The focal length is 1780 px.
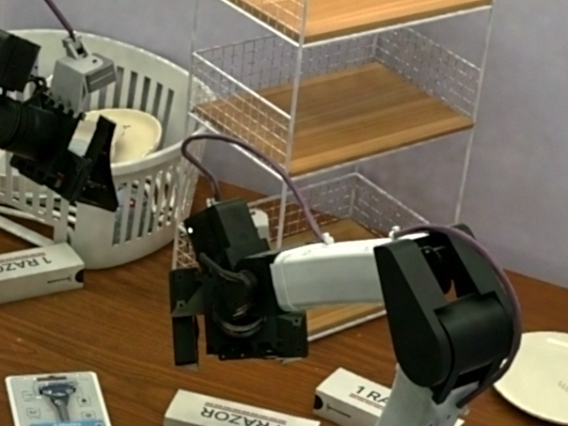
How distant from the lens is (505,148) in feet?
7.618

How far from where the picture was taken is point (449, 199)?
238.8 cm

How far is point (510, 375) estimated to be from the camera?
7.084 feet

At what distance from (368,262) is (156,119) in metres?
0.983

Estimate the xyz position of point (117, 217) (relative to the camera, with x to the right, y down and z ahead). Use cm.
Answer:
(-21.2, 0.6, 227.1)

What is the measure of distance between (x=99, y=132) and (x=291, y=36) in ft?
0.778

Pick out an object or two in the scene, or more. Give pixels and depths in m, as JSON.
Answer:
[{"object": "razor blister pack", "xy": [67, 424], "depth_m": 1.955}, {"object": "white laundry basket", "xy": [91, 242], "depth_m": 2.257}]

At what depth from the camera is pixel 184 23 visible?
8.029ft

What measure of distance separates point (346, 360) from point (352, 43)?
0.447 m

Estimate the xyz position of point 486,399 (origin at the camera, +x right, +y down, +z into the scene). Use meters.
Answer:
(0.242, 0.222, 2.120)

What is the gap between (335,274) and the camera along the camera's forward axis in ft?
5.208

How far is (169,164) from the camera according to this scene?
89.11 inches

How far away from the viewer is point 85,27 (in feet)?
8.261

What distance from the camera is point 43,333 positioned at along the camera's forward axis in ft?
7.035

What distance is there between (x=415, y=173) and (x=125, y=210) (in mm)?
406
